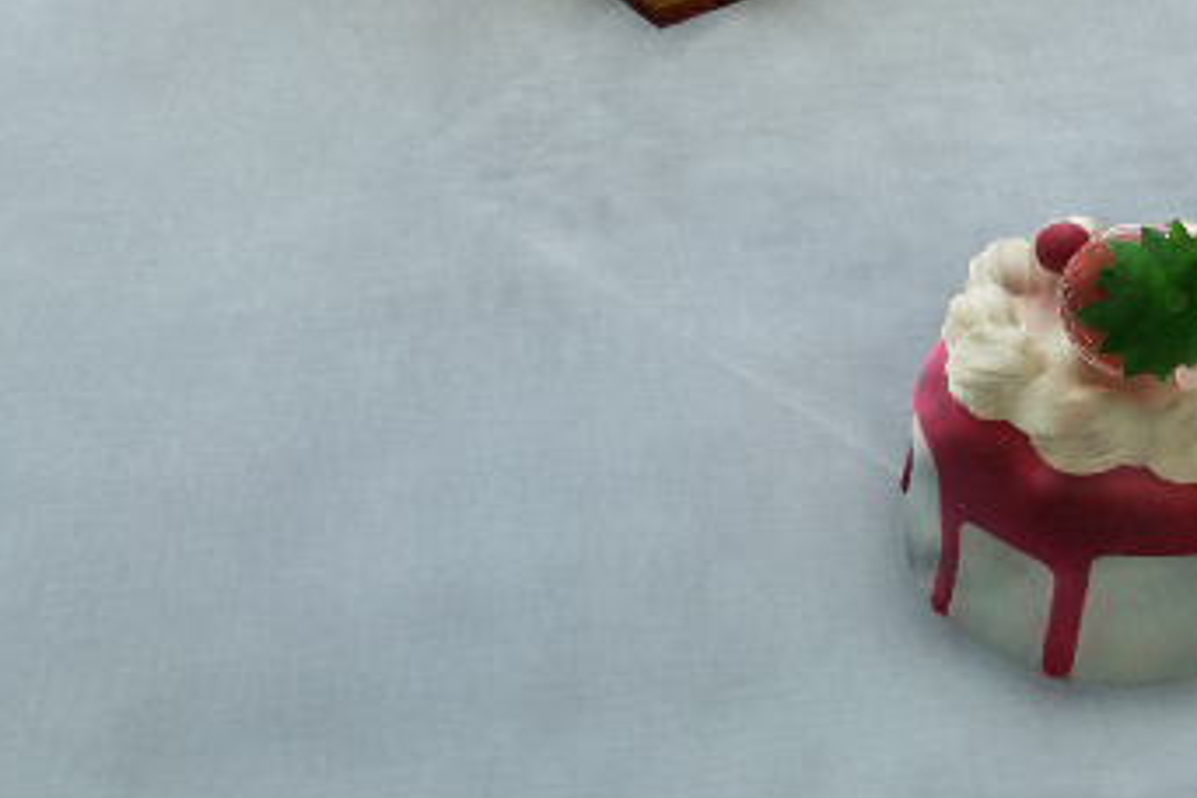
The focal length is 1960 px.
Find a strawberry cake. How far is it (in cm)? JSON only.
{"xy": [1149, 362], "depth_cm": 27.2}
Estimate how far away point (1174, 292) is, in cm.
26.6
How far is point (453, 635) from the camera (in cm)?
31.2
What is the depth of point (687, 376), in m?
0.361
